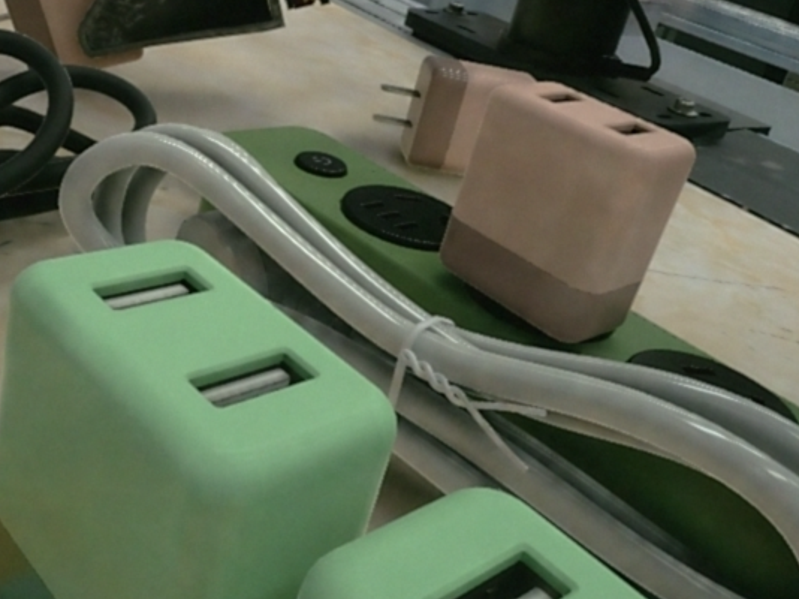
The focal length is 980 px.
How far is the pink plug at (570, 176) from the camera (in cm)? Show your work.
True size ≈ 5.0 cm
Opposite edges: (513, 312), (602, 103)
Apparent size = √((602 − 513)² + (312 − 103)²) = 227 px
Depth = focal length × true size ÷ apparent size = 980 × 5.0 ÷ 227 = 21.6 cm
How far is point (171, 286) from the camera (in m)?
0.112
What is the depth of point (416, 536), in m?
0.079
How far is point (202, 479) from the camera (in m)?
0.084
